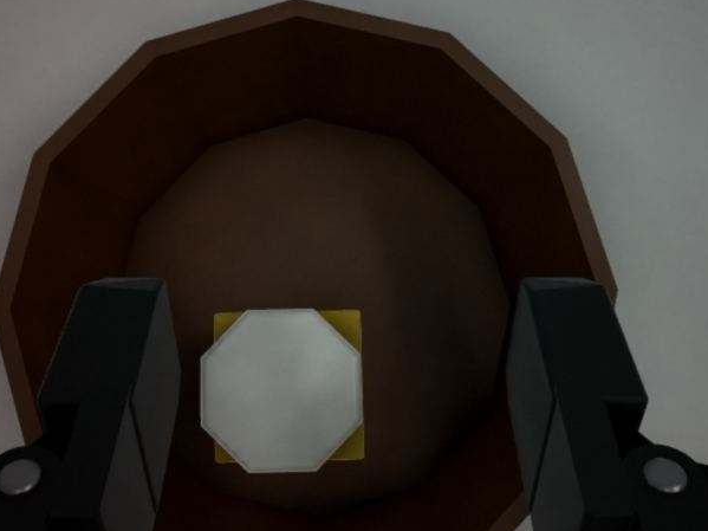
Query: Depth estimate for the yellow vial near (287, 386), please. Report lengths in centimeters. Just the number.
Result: 10.3
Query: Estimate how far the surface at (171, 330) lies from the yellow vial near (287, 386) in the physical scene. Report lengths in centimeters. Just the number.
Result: 1.5
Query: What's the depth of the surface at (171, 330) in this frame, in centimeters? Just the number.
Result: 9.7
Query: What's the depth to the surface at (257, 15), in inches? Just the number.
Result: 5.4
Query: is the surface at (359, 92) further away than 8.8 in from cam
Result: Nope.
